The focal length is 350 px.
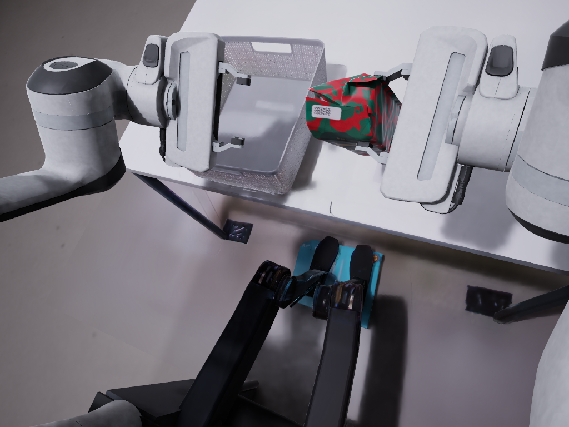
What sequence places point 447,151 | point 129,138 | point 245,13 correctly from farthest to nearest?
point 245,13
point 129,138
point 447,151

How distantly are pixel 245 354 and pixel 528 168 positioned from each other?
30.60 inches

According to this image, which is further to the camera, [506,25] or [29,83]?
[506,25]

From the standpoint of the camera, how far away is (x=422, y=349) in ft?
4.182

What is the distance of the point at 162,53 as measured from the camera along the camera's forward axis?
49.0cm

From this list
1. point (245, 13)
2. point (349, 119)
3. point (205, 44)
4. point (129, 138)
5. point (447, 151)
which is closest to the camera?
point (447, 151)

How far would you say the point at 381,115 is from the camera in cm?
43.0

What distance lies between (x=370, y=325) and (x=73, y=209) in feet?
5.442

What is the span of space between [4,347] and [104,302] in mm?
558

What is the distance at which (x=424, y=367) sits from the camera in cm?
125.3

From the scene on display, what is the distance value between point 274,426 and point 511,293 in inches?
38.36

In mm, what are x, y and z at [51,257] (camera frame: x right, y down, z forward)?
(-1221, 229, 1826)

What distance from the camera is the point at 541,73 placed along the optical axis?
0.750 m

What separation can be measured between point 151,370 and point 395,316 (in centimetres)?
104.1

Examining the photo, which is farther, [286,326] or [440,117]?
[286,326]

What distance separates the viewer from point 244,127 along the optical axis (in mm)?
877

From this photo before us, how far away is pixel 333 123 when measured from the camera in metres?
0.444

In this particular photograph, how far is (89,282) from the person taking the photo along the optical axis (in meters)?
1.714

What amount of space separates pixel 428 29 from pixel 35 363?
201.8cm

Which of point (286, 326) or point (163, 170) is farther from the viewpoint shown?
point (286, 326)

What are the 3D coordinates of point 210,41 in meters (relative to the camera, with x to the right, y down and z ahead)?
(-0.103, -0.239, 0.482)

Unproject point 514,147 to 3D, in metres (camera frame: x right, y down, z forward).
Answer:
(0.223, -0.064, 0.337)

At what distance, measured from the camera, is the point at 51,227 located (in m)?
1.902
